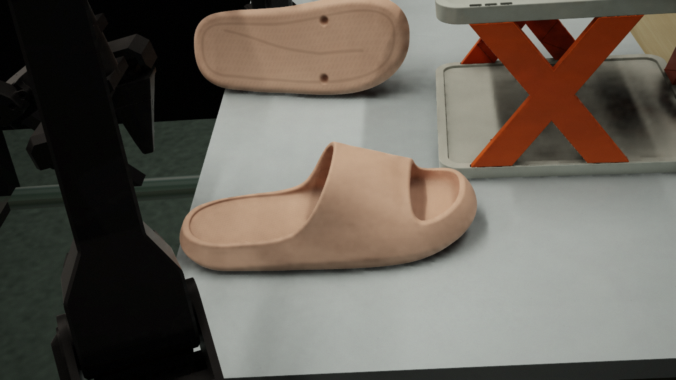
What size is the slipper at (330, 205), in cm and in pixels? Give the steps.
Actual size ≈ 25.4 cm
Opposite edges: (192, 209), (476, 201)
Size in the image = √((476 − 192)² + (209 − 201)²) = 284 px
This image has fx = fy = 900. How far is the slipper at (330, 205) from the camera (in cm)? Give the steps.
Distance from the camera = focal length × actual size / size in the image = 900 × 25.4 / 284 = 80.5 cm
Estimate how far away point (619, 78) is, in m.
0.995
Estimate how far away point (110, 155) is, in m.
0.493
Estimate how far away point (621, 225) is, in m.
0.780
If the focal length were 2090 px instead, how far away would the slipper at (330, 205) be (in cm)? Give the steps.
Distance from the camera = focal length × actual size / size in the image = 2090 × 25.4 / 284 = 186.9 cm
